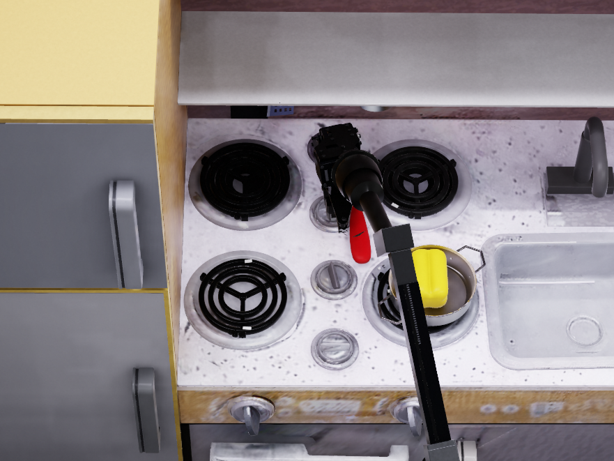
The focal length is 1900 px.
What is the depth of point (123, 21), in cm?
179.5
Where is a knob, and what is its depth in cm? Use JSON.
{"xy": [334, 349], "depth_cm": 215.4}
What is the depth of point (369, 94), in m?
2.123
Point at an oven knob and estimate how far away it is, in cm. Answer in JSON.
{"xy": [256, 411], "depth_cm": 216.6}
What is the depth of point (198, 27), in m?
2.171
